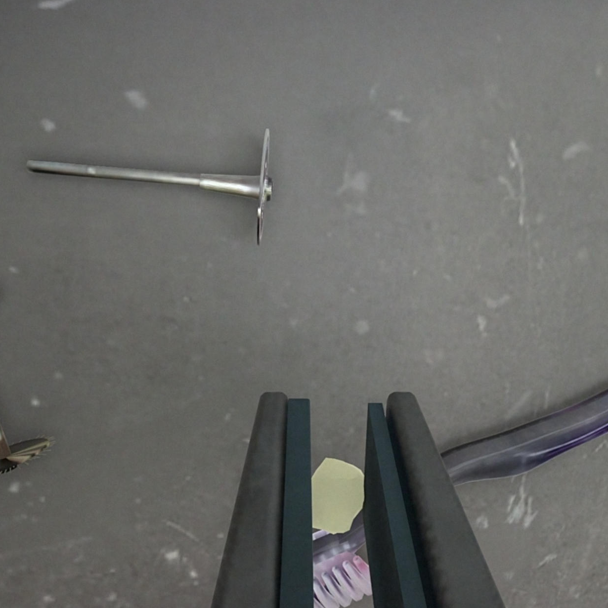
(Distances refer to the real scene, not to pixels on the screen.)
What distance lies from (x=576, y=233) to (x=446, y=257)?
3.4 cm

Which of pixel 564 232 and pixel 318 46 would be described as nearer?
pixel 318 46

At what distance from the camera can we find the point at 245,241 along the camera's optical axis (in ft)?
0.410

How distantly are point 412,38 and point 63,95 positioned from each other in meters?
0.071

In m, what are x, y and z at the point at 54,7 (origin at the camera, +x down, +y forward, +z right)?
(-0.054, 0.106, -0.045)

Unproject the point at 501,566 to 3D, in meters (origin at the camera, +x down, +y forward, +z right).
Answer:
(0.074, 0.165, 0.055)

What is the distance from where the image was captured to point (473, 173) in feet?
0.435

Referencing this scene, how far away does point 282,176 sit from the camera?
0.123m

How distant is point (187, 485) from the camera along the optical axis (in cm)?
13.6

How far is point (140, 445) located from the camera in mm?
131

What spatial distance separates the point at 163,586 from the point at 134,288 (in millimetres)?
74

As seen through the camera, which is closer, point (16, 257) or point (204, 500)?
point (16, 257)

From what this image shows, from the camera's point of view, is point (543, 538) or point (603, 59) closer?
point (603, 59)

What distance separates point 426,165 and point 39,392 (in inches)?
3.80

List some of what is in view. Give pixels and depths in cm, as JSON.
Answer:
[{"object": "wire wheel brush bur", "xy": [26, 448], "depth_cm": 11.7}, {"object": "purple toothbrush", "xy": [509, 449], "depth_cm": 14.3}, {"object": "silver disc", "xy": [224, 185], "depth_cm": 10.9}]

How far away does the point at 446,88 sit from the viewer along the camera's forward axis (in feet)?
0.414

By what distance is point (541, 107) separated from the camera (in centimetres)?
13.2

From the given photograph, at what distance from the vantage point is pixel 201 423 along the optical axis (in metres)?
0.133
